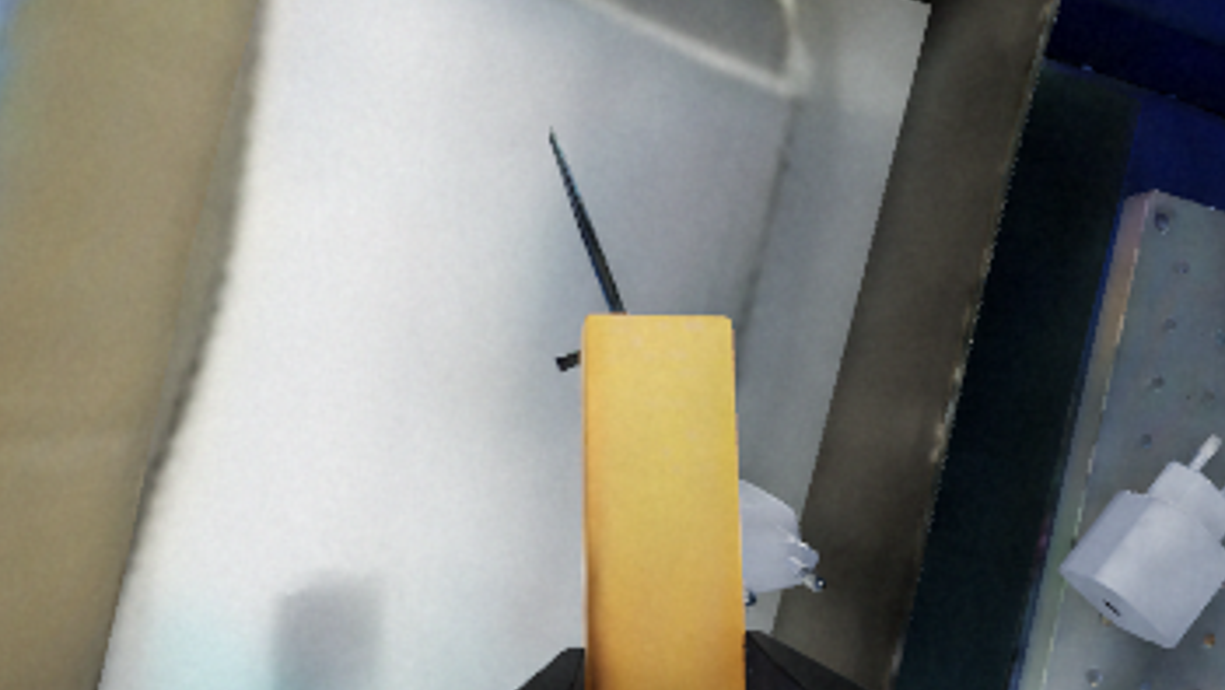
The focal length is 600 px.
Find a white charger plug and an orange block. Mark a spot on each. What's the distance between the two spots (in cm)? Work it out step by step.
White charger plug: pixel (1153, 558), depth ≈ 21.6 cm
Orange block: pixel (684, 635), depth ≈ 8.5 cm
Difference across the image ≈ 18.3 cm
Depth difference = 21.6 - 8.5 = 13.1 cm
Total distance = √(difference across the image² + depth difference²) = √(18.3² + 13.1²) = 22.5 cm
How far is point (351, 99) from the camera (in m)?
0.193
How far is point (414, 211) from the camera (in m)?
0.201
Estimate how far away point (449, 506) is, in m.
0.208
